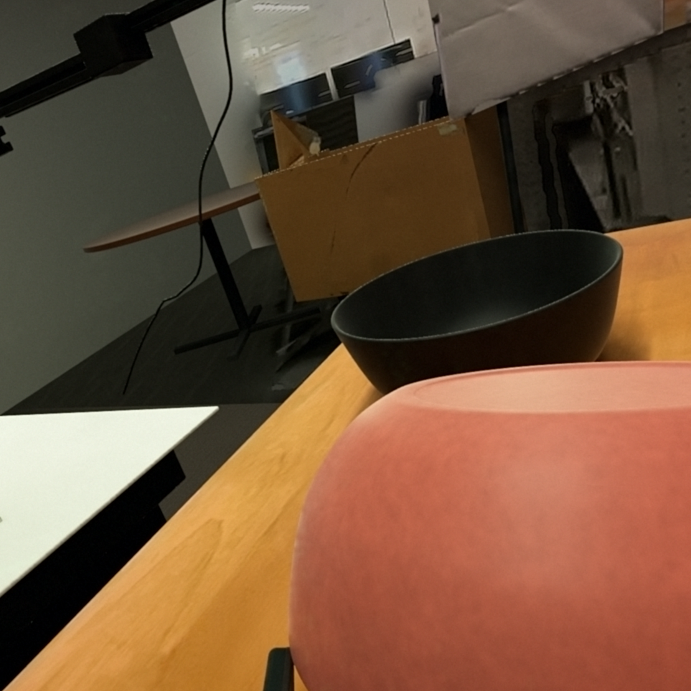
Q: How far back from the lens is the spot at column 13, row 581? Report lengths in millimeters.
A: The spot at column 13, row 581 sits about 316 mm away.
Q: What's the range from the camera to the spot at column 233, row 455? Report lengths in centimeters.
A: Estimated at 39.5 cm.
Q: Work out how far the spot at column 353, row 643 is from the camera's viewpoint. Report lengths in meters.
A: Approximately 0.124 m.
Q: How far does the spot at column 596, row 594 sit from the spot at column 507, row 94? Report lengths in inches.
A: ~53.2 in
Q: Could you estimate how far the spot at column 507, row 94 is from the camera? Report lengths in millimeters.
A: It's about 1299 mm away.
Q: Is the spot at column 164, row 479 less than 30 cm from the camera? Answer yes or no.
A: no
